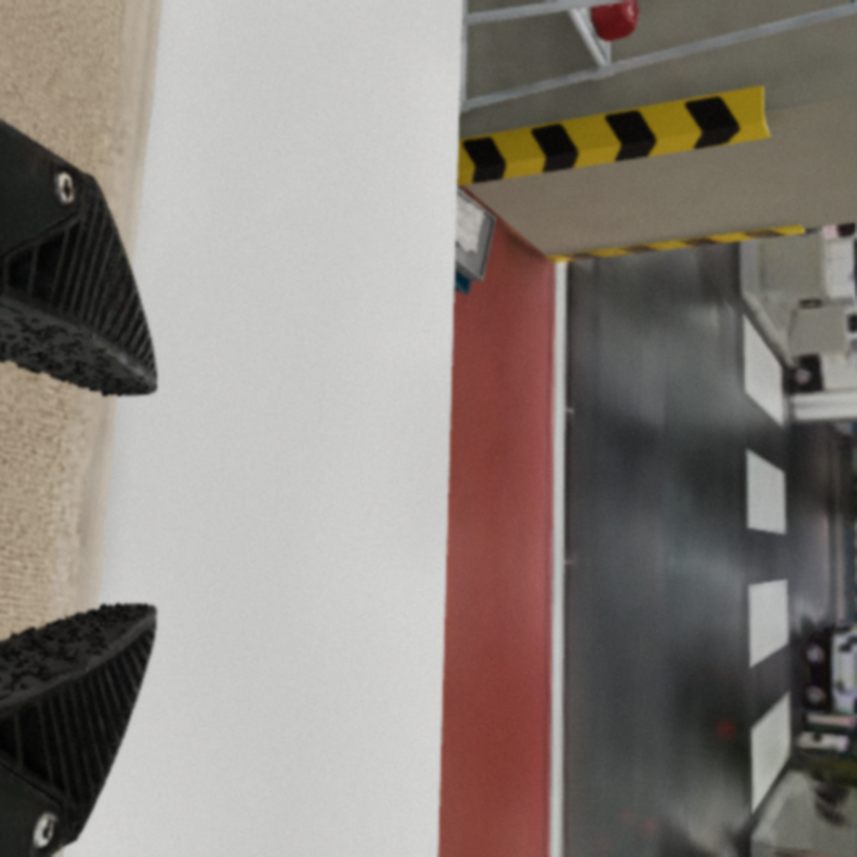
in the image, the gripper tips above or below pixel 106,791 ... above
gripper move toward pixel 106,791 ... left: 8 cm, down: 11 cm and forward: 15 cm
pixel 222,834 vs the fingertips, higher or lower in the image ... lower
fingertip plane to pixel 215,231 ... 20 cm
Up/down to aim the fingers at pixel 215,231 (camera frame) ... up
